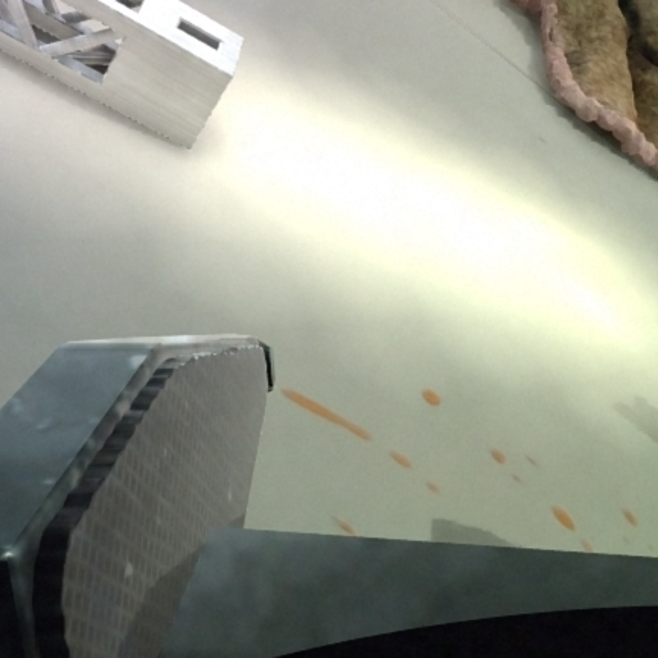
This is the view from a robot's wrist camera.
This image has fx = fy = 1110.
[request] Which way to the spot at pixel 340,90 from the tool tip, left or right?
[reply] Left
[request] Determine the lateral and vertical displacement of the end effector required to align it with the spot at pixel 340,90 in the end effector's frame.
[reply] 5.5 cm left / 1.6 cm down
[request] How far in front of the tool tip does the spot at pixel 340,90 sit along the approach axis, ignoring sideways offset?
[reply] 24.3 cm
